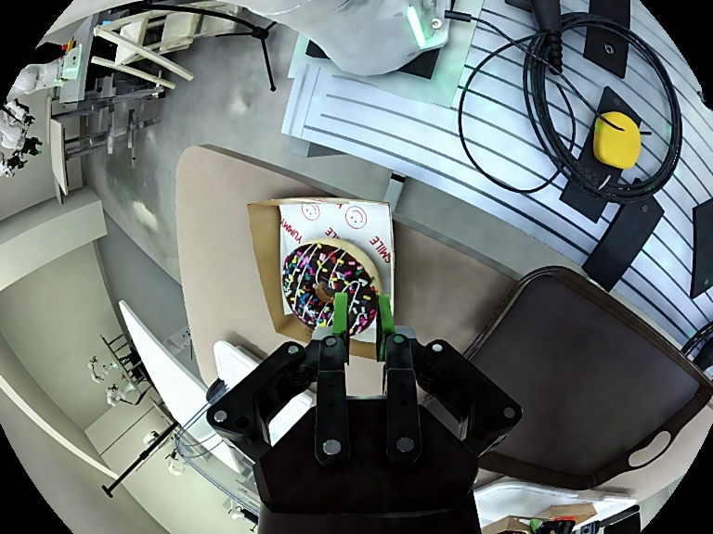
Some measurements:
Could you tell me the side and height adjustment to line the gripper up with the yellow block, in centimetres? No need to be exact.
right: 28 centimeters, then up: 14 centimeters
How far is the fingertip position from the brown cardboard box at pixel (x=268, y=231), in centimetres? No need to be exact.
13 centimeters
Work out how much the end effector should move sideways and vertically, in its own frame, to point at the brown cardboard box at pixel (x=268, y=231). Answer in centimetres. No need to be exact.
left: 9 centimeters, then up: 2 centimeters
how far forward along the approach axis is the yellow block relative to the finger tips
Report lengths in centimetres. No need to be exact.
7 centimeters
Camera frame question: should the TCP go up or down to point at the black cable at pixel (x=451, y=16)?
up
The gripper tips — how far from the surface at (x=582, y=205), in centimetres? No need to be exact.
29 centimeters
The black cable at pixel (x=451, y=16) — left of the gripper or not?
no
